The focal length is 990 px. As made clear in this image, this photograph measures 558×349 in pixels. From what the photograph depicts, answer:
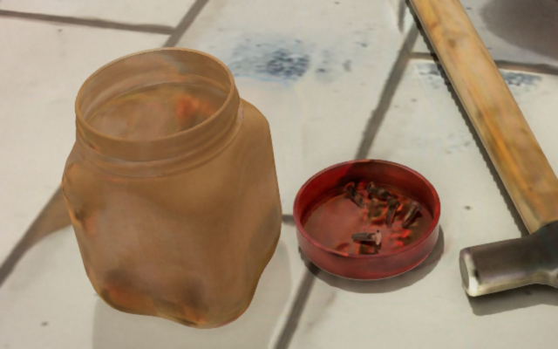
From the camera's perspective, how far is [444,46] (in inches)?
20.25

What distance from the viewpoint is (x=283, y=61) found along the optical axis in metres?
0.55

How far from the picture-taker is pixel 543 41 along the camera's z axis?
1.770 ft

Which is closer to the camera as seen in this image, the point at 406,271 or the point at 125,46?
the point at 406,271

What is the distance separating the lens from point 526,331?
38.8 centimetres

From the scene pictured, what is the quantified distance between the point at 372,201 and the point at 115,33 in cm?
21.3

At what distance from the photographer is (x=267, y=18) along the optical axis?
58.0 cm

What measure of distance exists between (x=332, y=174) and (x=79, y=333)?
13.2cm

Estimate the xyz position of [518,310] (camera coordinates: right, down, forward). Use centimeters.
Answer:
(9.6, 5.4, 39.7)

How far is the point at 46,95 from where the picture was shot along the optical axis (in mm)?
538

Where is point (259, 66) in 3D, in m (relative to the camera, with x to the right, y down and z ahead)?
(-0.011, -0.059, 0.543)

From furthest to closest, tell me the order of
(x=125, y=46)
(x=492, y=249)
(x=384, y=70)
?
(x=125, y=46), (x=384, y=70), (x=492, y=249)

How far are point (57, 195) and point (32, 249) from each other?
3.7 cm

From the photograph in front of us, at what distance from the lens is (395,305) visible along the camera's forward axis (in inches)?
15.89

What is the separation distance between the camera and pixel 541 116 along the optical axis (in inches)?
19.29

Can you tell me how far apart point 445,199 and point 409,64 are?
110 millimetres

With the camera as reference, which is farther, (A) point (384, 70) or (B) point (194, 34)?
(B) point (194, 34)

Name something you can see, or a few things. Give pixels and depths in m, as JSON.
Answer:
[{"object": "orange-brown jar", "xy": [214, 195], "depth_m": 0.357}, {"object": "hammer", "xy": [509, 161], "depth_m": 0.439}, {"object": "small metal fastener", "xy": [350, 188], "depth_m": 0.450}]
